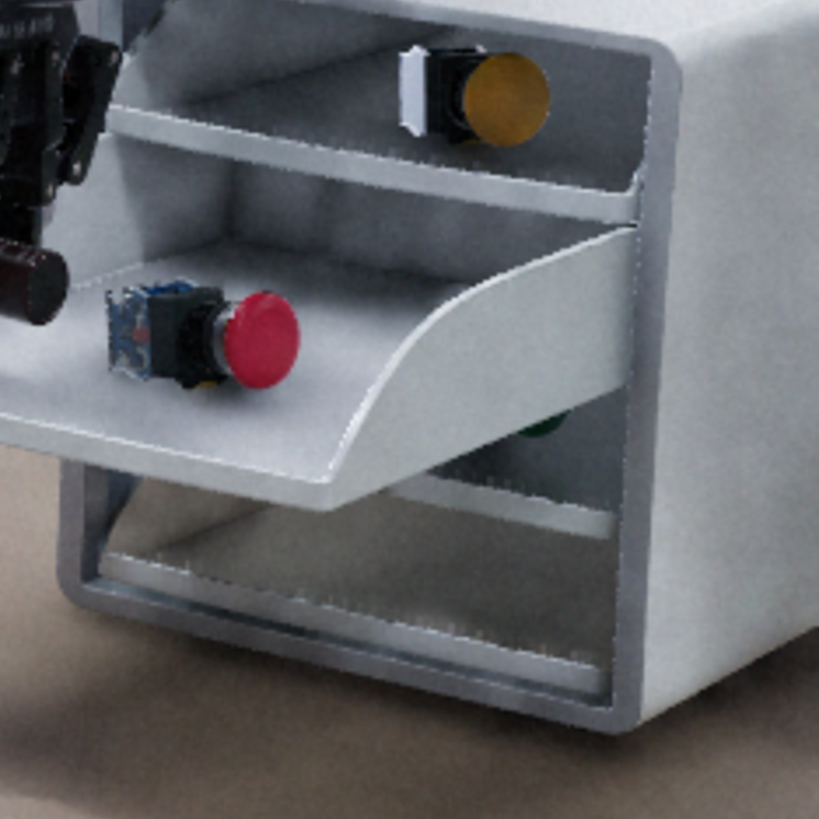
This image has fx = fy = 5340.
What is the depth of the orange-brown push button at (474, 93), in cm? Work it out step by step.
Real size ≈ 4.1 cm
Edge pixels: (474, 45), (474, 142)
Apparent size = 142 − 45 = 97 px
Distance from the camera = focal length × real size ÷ apparent size = 5340 × 4.1 ÷ 97 = 225.7 cm
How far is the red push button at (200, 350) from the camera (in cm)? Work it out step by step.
Real size ≈ 4.0 cm
Edge pixels: (199, 388), (204, 287)
Apparent size = √((204 − 199)² + (388 − 287)²) = 101 px
Distance from the camera = focal length × real size ÷ apparent size = 5340 × 4.0 ÷ 101 = 211.5 cm
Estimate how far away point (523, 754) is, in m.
2.18
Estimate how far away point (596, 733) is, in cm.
220.6
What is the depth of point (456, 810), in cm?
210.8
